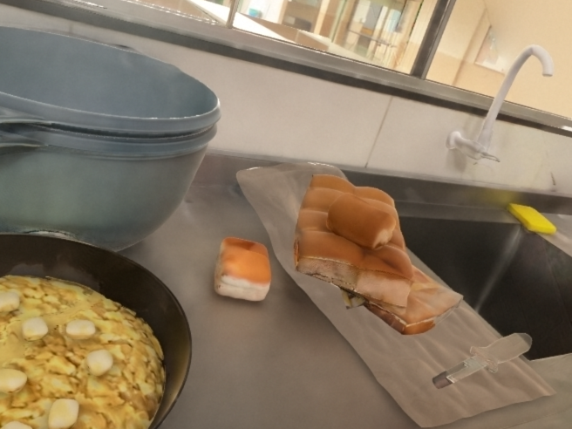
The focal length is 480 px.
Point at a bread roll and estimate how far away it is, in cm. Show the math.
Position in the image: (253, 270)
Edges: (239, 298), (248, 240)
Span in pixels = √((248 - 239)² + (298 - 240)²) = 59 px
Actual span ≈ 7.8 cm
Depth = focal length · actual span / span in pixels = 480 · 7.8 / 59 = 63.5 cm
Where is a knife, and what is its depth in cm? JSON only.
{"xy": [491, 353], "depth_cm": 61.0}
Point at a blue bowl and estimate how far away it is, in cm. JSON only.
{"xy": [35, 64], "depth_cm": 65.3}
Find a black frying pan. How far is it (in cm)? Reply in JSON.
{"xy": [161, 309], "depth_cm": 44.8}
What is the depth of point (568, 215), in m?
1.478
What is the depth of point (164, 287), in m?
0.451
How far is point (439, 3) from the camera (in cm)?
106.8
